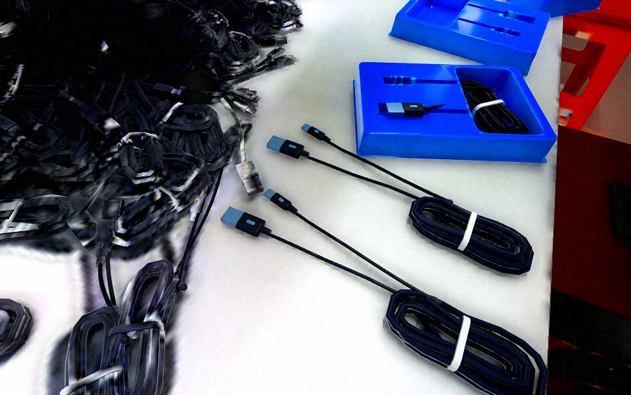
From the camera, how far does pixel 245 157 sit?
247 mm

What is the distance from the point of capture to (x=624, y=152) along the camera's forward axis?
0.883 m

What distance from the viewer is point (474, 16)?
13.60 inches

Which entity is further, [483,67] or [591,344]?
[591,344]

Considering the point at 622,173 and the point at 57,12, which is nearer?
the point at 57,12

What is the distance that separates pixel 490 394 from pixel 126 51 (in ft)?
1.195

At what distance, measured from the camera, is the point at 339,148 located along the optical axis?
256mm

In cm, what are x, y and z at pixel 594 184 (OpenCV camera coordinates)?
(69.4, -3.2, 81.5)

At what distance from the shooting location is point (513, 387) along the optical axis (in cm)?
15.7

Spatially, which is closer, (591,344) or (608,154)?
(591,344)

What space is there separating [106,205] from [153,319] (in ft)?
0.292

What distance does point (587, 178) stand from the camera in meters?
0.827

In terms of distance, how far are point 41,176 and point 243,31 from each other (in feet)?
0.729

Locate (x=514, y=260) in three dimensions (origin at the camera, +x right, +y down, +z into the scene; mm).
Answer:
(119, 38, 196)

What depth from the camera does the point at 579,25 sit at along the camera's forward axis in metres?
1.102

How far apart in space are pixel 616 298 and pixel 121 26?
2.997 ft

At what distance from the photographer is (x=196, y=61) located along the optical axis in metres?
0.296
